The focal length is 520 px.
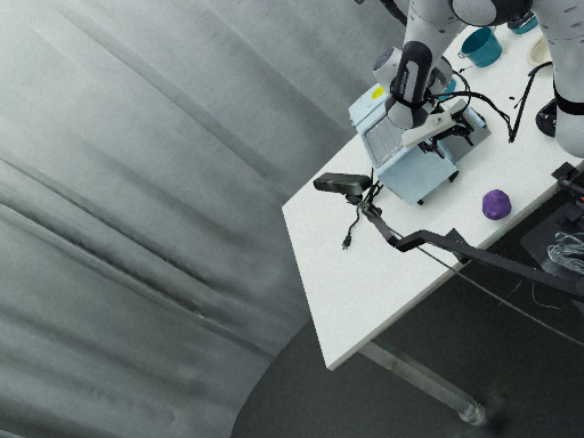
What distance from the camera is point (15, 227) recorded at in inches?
90.45

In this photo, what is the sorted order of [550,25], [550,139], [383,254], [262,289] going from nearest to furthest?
[550,25] → [550,139] → [383,254] → [262,289]

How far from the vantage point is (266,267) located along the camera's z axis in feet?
9.066

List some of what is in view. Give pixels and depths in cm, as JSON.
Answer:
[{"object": "teal pot", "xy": [487, 48], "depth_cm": 172.6}, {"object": "round purple toy", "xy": [495, 208], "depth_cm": 135.3}]

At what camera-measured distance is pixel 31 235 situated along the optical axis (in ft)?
7.659

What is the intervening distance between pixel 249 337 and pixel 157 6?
1.796m

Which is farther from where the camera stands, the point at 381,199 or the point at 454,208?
the point at 381,199

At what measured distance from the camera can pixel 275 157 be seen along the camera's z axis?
2426mm

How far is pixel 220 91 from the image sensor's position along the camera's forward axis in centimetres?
220.8

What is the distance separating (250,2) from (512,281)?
1.552m

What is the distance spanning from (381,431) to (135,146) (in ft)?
5.376

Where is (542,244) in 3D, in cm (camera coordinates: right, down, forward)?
(63.0, 6.5, 130.8)

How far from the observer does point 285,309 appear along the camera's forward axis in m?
2.929

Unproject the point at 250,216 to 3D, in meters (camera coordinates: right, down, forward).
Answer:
(-0.207, -0.014, 2.578)

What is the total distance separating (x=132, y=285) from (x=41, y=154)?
2.506 feet

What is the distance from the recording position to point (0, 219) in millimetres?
2263

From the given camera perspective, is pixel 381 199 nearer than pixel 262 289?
Yes

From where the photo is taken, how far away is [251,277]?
276.8 centimetres
